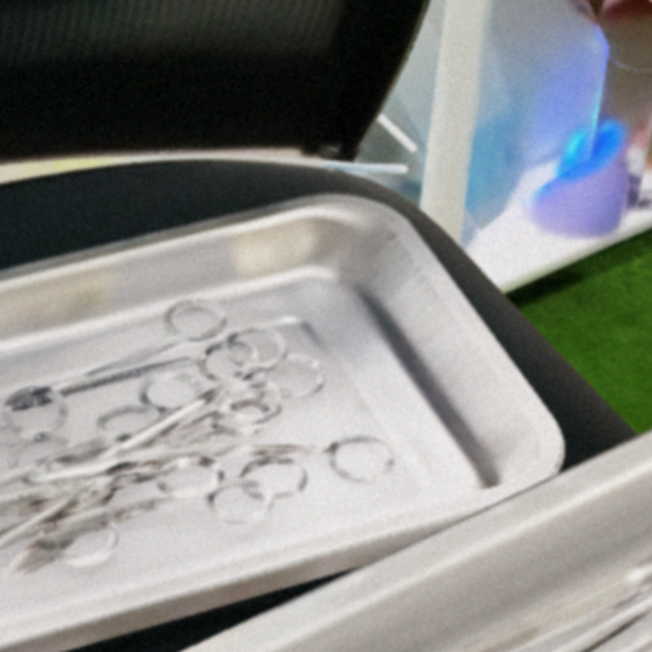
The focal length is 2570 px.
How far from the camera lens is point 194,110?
124.9cm

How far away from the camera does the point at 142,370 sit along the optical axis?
3.598ft

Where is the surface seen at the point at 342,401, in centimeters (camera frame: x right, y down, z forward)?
(0.7, 3.2, 108.7)

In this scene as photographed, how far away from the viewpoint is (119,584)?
1003 mm

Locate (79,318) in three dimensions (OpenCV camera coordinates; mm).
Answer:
(-108, -3, 1120)

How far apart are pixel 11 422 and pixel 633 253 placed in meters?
1.088

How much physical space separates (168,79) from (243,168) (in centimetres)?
6.5

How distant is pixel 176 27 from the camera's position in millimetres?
1194

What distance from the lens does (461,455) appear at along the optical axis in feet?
3.487

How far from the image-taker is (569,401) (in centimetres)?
112.8

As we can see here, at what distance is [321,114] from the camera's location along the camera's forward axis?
4.161 feet

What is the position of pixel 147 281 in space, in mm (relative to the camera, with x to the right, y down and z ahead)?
(-78, -19, 1126)

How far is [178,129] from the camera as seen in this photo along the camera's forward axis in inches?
49.57

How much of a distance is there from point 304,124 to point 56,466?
305 mm

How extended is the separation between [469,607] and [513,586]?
0.56 inches

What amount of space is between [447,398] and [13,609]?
0.213 m

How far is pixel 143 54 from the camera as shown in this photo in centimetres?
120.3
